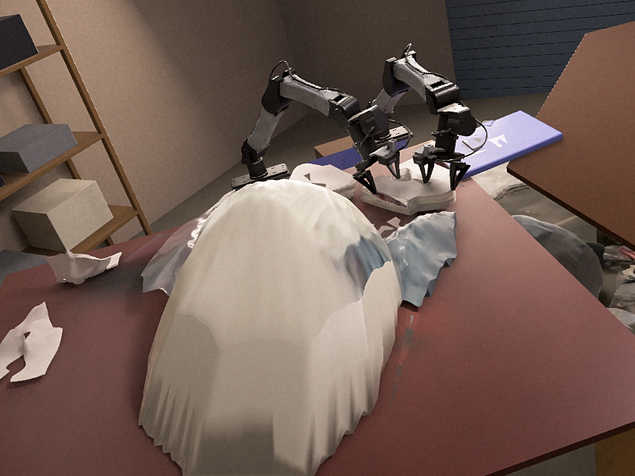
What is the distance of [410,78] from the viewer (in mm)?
1774

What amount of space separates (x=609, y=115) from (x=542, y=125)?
219mm

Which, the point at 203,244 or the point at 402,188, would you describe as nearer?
the point at 203,244

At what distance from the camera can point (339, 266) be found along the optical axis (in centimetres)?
139.8

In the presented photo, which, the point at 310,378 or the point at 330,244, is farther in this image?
the point at 330,244

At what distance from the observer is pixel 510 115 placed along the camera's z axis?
212.2 centimetres

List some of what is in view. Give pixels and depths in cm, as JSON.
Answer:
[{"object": "white irregular sheet", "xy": [62, 264], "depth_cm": 188.2}, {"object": "light blue rectangular slab", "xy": [525, 138], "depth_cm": 194.8}]

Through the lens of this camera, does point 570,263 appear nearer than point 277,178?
No

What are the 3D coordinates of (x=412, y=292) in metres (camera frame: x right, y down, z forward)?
(0.221, 0.128, 1.449)

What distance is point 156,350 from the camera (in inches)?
56.70

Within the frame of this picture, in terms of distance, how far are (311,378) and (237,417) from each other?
6.25 inches

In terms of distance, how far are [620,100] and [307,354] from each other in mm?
1496

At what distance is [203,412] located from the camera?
1.228 meters

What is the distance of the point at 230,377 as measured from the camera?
125.1 centimetres

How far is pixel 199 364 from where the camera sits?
1.310m

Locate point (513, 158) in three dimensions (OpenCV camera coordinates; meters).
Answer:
(0.600, -0.245, 1.890)

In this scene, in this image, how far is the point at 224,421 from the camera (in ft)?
3.944

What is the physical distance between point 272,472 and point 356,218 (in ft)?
2.194
